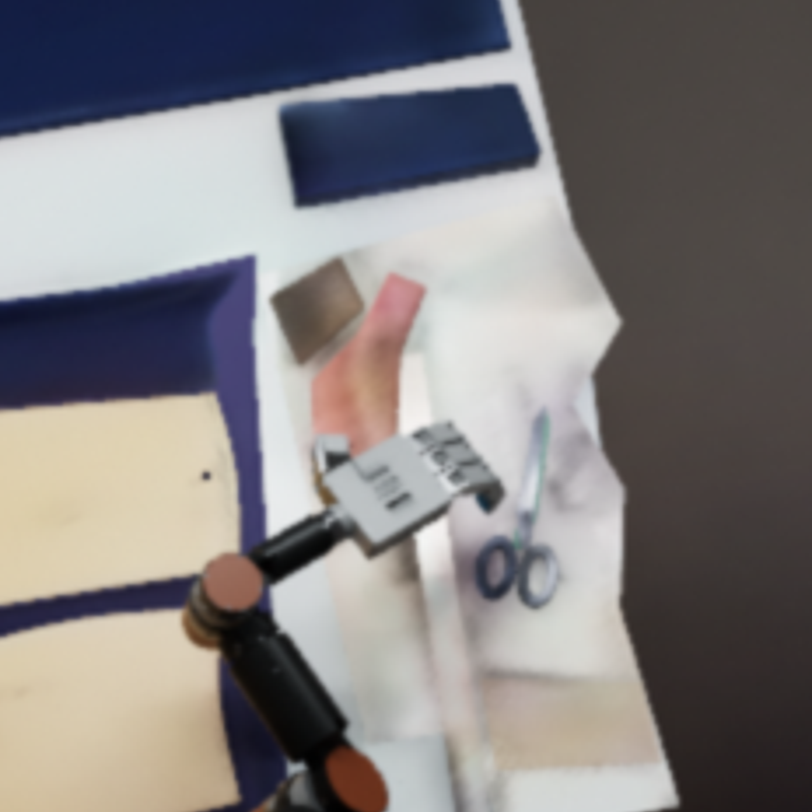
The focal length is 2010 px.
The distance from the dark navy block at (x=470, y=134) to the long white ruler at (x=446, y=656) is 0.7 m.
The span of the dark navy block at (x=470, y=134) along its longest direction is 0.3 m.
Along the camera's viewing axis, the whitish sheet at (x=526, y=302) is 2.6 m out.
